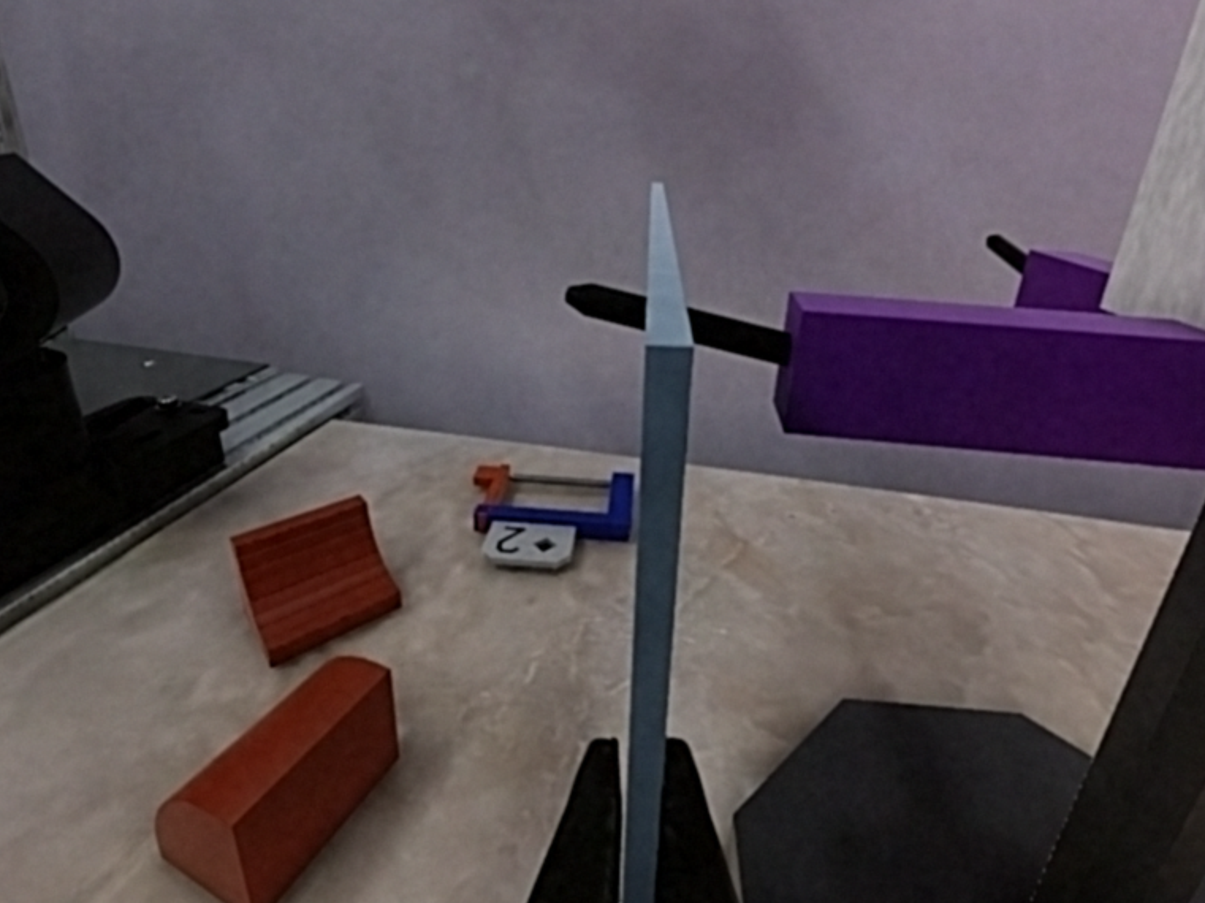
Hey, how wide's the round moulding at (219,829)? I need it in inches. -> Close to 1.7 inches.
How far apart, point to point, are the hollow moulding at (333,561) and the round moulding at (219,829)? I need it in inches. -> I get 5.0 inches.
